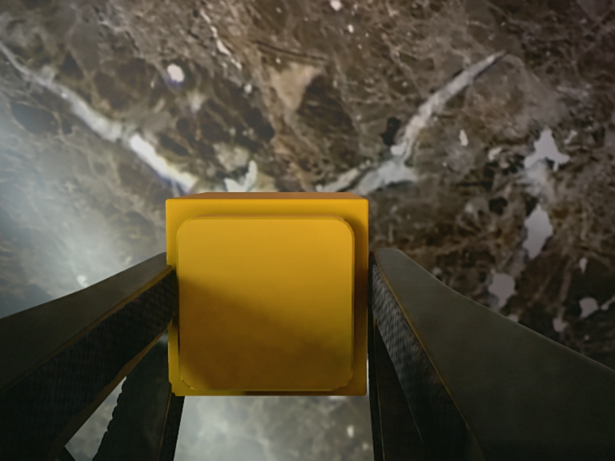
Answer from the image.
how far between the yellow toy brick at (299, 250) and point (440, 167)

0.110 metres.

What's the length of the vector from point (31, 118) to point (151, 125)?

0.037 metres.

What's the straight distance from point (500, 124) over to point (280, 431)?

0.117 metres.

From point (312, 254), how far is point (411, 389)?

0.035 metres.

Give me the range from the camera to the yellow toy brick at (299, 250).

0.093 metres.

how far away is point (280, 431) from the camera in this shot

0.196 metres.

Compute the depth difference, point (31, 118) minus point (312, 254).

0.099 metres.

